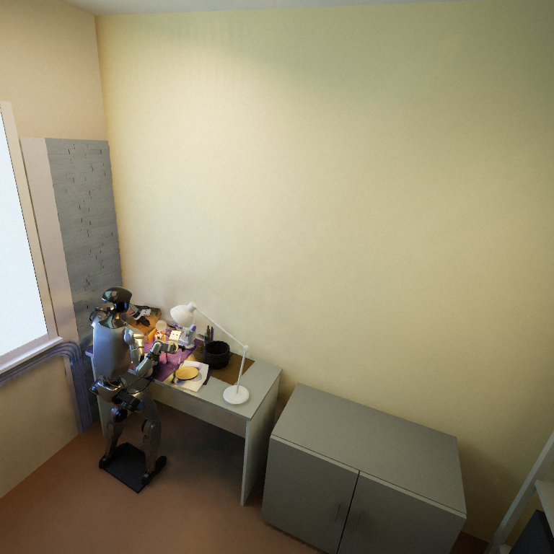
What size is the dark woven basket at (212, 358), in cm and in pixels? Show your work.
Actual size ≈ 18.7 cm
Edges: (216, 340), (216, 369)
Apparent size = 369 − 340 = 29 px
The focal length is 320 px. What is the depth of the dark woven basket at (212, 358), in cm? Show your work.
Depth = focal length × actual size / apparent size = 320 × 18.7 / 29 = 206.3 cm
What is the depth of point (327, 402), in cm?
188.4
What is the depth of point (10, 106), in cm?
150.0
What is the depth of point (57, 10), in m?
1.599
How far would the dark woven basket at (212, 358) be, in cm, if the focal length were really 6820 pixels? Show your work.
Depth = focal length × actual size / apparent size = 6820 × 18.7 / 29 = 4397.7 cm
